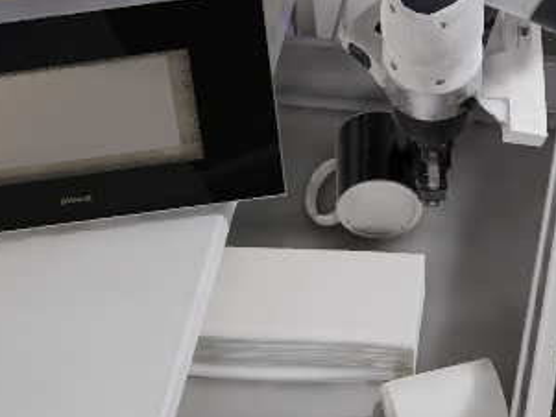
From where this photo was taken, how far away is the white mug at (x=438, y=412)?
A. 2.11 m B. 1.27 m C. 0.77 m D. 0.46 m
A. 2.11 m
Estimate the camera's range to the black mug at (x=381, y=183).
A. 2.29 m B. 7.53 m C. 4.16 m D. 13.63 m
A. 2.29 m
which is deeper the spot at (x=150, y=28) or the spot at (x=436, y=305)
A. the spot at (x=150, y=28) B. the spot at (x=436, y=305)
B. the spot at (x=436, y=305)
